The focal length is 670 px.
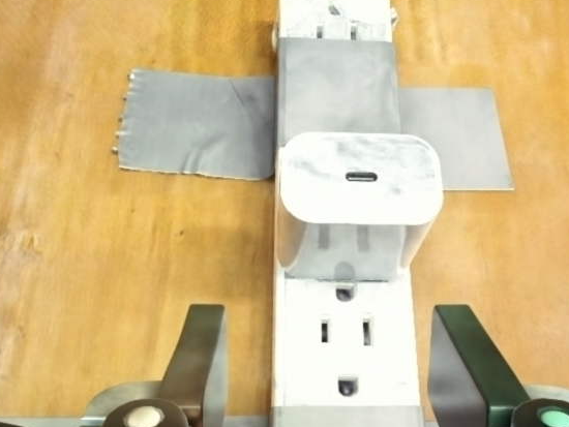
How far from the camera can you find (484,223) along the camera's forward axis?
24.8 centimetres

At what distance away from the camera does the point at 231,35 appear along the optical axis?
0.282 m

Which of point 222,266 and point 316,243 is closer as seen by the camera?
point 316,243

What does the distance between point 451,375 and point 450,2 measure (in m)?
0.217

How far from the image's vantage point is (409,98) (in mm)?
269

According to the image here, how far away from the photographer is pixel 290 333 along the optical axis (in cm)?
19.9

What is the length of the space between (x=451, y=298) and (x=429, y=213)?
0.075 meters

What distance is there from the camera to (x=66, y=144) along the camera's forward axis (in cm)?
25.6

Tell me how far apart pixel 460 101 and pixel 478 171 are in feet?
0.106

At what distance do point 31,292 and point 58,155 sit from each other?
0.055 meters

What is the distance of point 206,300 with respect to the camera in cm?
23.1

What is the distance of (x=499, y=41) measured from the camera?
28.6cm

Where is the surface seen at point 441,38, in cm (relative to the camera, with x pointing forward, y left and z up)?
(28.5, -6.7, 7.5)

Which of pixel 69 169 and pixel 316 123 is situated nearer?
pixel 316 123

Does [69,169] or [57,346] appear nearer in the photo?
[57,346]

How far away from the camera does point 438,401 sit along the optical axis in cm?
13.1

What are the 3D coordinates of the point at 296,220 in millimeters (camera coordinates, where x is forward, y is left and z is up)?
(169, -3, -2)
